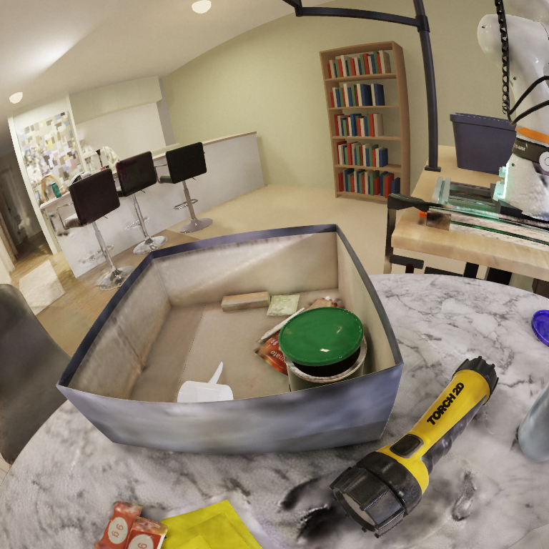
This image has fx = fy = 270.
Which is nearer to us in this shot, the shoe box seen at (165, 349) or the green round lid seen at (313, 327)? Answer in a sentence.
Answer:
The nearer to the camera, of the shoe box seen at (165, 349) and the green round lid seen at (313, 327), is the green round lid.
Report the depth value at the wooden block seen at (251, 302). Answer in a sentence.
Answer:
The wooden block seen at (251, 302) appears at a camera distance of 42.9 cm.
Depth of the light green sachet seen at (283, 301) from the viewer? Answer in a sentence.
Answer:
In camera coordinates, the light green sachet seen at (283, 301) has a depth of 43.1 cm.
Determine whether the small red packet seen at (131, 510) or the spot at (251, 254) is closer to the camera. Answer in a sentence.
Answer:
In this photo, of the small red packet seen at (131, 510) and the spot at (251, 254), the one closer to the camera is the small red packet seen at (131, 510).
Can you measure the wooden block seen at (251, 302) to the shoe box seen at (165, 349)? Reply in plain English.
Answer:
Straight-line distance, the wooden block seen at (251, 302) to the shoe box seen at (165, 349): 15.4 cm.
